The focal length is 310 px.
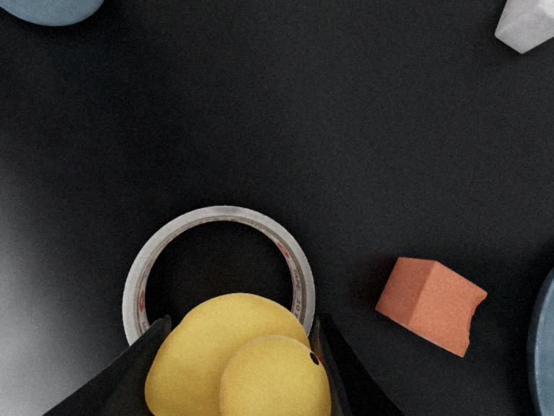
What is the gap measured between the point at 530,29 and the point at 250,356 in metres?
0.258

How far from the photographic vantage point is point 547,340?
0.202m

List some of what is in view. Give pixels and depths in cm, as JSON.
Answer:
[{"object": "white tape roll", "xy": [134, 324], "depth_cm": 13.8}, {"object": "orange block", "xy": [418, 289], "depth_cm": 15.5}]

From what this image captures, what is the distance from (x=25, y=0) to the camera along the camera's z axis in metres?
0.132

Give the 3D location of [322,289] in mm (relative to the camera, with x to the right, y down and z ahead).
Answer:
(26, 45, 176)

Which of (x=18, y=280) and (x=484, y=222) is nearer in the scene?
(x=18, y=280)

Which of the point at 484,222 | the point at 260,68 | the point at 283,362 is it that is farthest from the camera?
the point at 484,222

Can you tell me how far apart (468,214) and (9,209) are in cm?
25.4

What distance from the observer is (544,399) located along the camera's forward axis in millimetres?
197

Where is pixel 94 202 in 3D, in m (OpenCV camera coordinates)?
(-0.090, -0.003, 0.156)

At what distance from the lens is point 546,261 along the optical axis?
0.210m

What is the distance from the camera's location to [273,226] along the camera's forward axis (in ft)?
0.508

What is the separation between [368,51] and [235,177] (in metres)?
0.116

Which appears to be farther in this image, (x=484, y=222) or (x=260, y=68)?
(x=484, y=222)

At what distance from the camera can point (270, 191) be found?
17.5 cm

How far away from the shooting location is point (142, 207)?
0.525ft

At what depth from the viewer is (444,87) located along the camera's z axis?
20.5cm

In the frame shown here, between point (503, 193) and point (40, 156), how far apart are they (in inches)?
10.64
